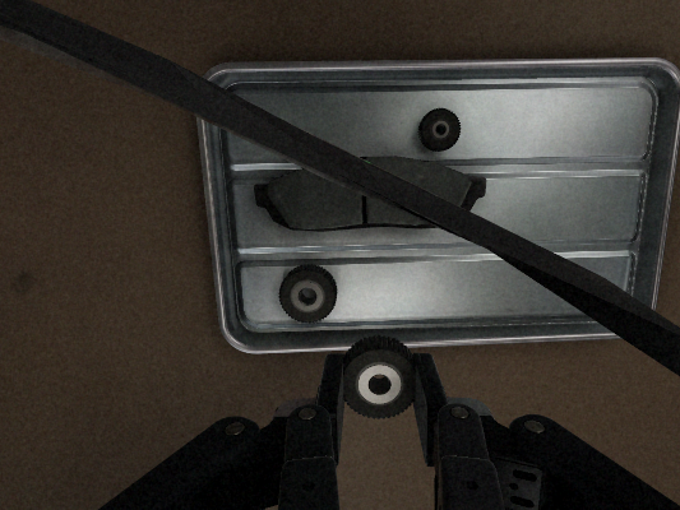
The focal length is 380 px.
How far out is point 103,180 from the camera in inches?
8.48

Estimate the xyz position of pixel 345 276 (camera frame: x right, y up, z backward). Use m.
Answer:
(0.003, -0.012, -0.212)

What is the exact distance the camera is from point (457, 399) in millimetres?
120

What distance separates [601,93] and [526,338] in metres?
0.13

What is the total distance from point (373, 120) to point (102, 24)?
141mm

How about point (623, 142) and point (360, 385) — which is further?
point (623, 142)

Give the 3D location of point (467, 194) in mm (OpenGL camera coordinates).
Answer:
(67, 31, -194)

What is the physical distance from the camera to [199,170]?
0.21m

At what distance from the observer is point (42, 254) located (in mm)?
226

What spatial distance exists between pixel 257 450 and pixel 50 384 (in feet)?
0.68

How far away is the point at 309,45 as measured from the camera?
7.62 inches

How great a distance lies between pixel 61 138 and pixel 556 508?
266mm

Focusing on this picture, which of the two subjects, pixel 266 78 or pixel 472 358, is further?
pixel 472 358

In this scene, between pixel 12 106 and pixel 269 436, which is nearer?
pixel 269 436

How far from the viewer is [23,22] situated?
0.02 m

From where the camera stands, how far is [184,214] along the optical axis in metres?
0.22

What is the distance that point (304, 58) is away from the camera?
7.68 inches

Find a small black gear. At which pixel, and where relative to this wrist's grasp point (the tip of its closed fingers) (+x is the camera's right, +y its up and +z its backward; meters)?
(433, 135), offset (0.031, 0.107, -0.034)
